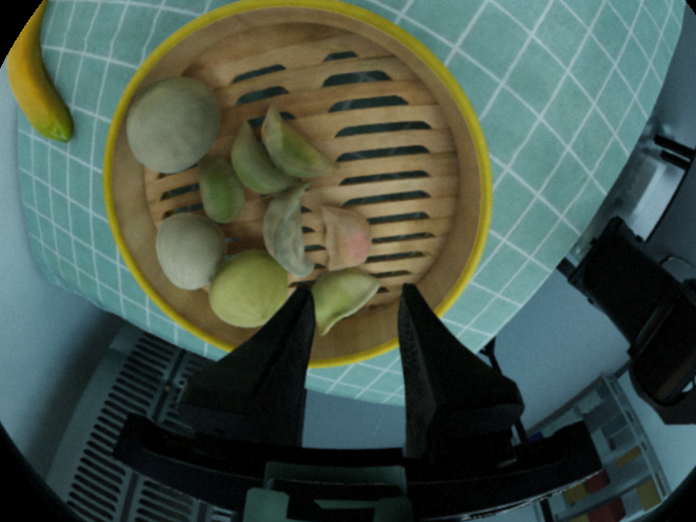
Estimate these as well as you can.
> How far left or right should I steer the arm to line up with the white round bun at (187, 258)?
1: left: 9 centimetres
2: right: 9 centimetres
1: left: 9 centimetres
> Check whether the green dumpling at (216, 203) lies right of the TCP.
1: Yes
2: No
2: No
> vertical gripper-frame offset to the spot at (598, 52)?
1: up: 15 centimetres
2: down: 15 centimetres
1: up: 15 centimetres
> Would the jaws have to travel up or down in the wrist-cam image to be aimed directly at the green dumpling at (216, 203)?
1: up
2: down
1: up
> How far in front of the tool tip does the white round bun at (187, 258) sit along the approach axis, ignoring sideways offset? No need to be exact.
2 centimetres.
